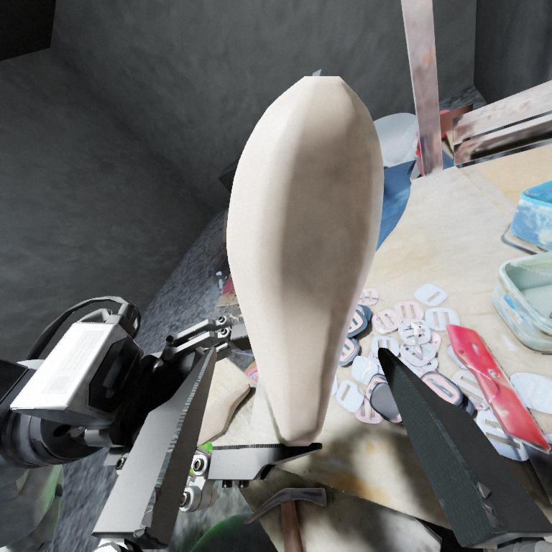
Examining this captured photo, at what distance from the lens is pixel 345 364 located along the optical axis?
1.199ft

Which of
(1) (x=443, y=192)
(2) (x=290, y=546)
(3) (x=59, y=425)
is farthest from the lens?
(1) (x=443, y=192)

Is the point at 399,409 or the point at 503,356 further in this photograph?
the point at 503,356

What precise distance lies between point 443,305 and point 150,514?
0.439 m

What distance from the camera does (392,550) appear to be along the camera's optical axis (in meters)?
0.274

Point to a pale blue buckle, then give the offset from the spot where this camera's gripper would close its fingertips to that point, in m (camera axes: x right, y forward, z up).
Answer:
(353, 401), offset (0.115, 0.221, -0.171)

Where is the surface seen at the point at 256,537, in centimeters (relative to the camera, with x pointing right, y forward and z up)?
(-5.1, 54.1, -70.1)

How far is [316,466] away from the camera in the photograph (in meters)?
0.314

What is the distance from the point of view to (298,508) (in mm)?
348

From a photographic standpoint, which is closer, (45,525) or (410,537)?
(410,537)

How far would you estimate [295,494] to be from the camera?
1.133 feet

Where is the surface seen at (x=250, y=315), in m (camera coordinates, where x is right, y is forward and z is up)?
(-0.011, 0.088, -0.017)

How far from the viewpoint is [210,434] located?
495 millimetres

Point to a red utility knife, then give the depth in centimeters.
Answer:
(476, 356), 27.4 centimeters

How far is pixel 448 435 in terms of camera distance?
0.206ft

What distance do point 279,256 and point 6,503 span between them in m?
0.375

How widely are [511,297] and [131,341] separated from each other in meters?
0.418

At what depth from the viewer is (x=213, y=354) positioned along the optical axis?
0.099 metres
